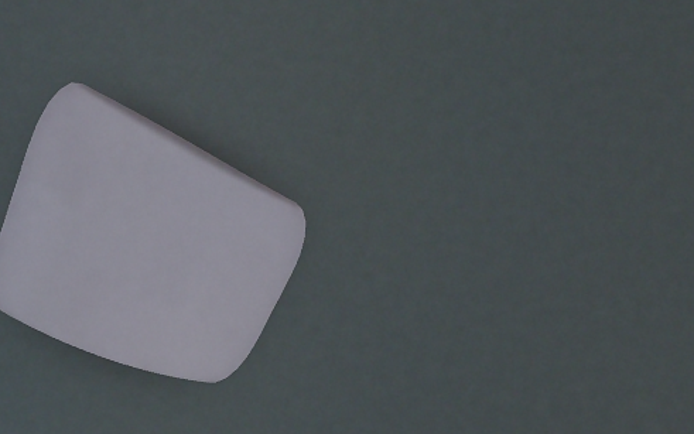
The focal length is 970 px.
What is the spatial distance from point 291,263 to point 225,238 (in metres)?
0.013

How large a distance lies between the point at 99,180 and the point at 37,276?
2.2 centimetres

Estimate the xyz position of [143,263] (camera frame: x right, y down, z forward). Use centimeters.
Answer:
(-3.3, 0.8, 15.6)

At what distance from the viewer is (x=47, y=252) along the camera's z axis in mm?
156

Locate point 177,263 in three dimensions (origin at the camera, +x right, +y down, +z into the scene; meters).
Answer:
(-0.028, 0.008, 0.156)

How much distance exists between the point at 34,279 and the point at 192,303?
0.087 ft

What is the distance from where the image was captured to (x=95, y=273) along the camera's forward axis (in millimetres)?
157

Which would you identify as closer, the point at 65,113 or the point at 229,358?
the point at 65,113

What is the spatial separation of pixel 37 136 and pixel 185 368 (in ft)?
0.160

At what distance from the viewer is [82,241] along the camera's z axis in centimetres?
15.4

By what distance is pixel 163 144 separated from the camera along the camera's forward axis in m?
0.146

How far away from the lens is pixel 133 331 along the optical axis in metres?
0.163

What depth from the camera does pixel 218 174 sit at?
14.9 cm

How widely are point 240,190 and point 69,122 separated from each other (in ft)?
0.092

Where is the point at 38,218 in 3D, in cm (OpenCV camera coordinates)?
(-5.0, 0.0, 15.4)

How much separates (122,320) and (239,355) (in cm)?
2.2

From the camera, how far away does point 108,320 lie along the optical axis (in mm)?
161

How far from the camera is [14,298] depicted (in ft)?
0.531

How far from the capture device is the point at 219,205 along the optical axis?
0.497 feet
